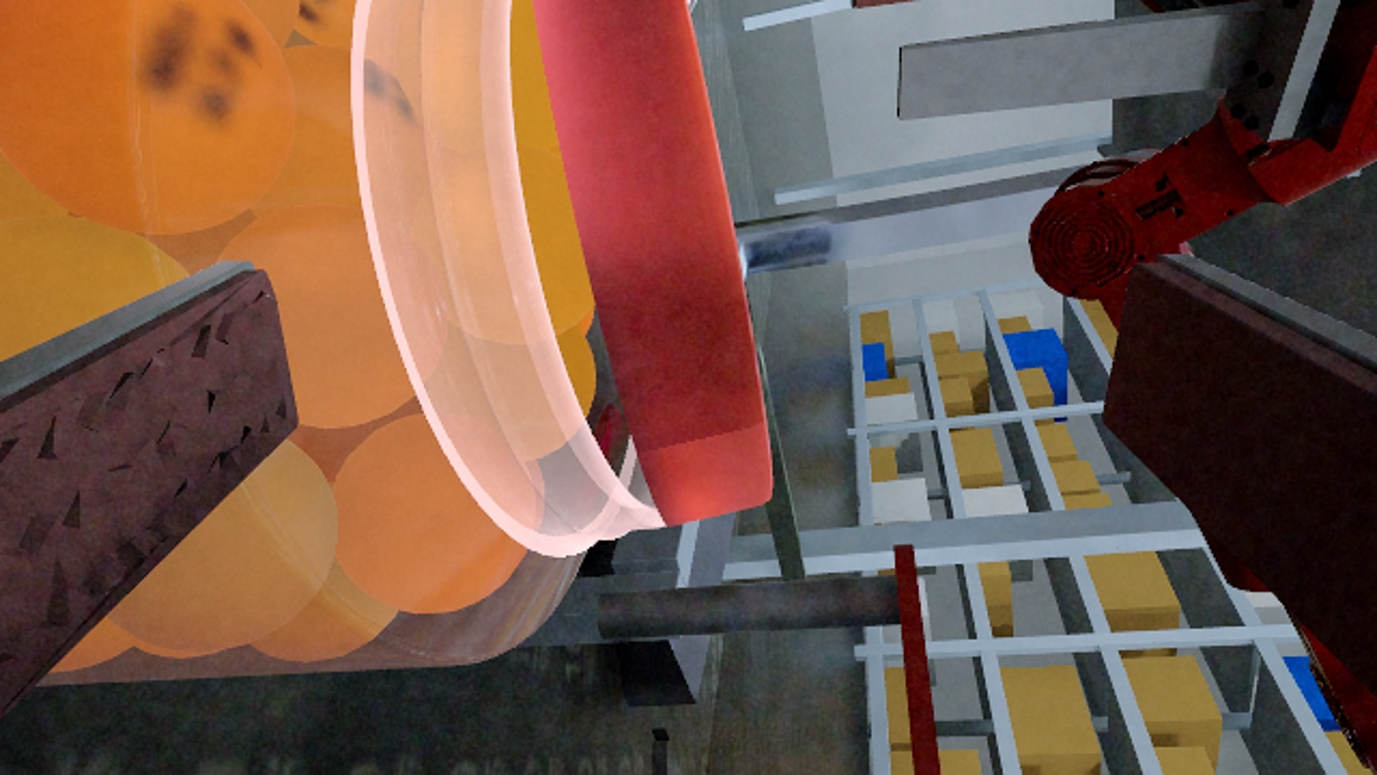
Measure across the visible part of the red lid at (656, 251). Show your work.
Real size ≈ 2.1 cm
Edges: (585, 266), (735, 236)
Size in the image = √((735 − 585)² + (266 − 236)²) = 153 px
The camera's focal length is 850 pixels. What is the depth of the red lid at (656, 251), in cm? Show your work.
Depth = focal length × real size / size in the image = 850 × 2.1 / 153 = 11.7 cm
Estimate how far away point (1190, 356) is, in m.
0.081
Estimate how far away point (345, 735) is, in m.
0.386
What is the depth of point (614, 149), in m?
0.114
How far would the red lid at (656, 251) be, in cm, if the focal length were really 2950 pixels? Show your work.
Depth = focal length × real size / size in the image = 2950 × 2.1 / 153 = 40.5 cm
